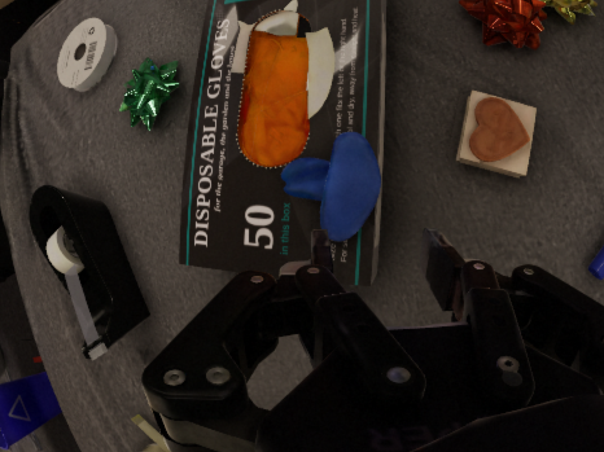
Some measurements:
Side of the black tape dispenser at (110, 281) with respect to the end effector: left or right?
Left.
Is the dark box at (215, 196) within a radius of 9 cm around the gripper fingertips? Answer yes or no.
No.
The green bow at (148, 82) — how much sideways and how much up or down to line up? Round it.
Left 17 cm, then up 8 cm.
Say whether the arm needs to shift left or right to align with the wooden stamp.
Right.
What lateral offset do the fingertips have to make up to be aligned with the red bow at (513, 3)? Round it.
Right 12 cm.
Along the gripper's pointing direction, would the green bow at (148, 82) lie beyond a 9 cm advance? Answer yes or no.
Yes.
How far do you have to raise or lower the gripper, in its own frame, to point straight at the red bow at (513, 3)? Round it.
Up 15 cm.
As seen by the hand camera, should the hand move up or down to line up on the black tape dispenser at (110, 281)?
Down.
